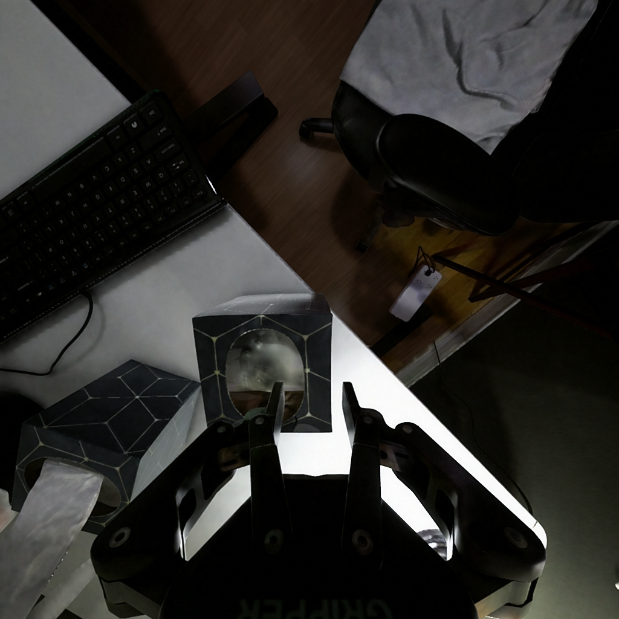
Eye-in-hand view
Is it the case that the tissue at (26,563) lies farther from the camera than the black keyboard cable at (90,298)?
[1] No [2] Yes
[1] No
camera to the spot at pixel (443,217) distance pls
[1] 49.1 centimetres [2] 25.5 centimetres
[1] 49.1 centimetres
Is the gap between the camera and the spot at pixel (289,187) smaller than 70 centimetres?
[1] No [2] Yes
[1] No
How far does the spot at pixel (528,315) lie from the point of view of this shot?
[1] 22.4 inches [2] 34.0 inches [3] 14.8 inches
[2] 34.0 inches
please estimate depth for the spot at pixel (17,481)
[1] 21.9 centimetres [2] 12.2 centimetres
[1] 21.9 centimetres
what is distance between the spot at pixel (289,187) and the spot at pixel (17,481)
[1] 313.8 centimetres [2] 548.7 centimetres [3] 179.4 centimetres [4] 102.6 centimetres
[4] 102.6 centimetres
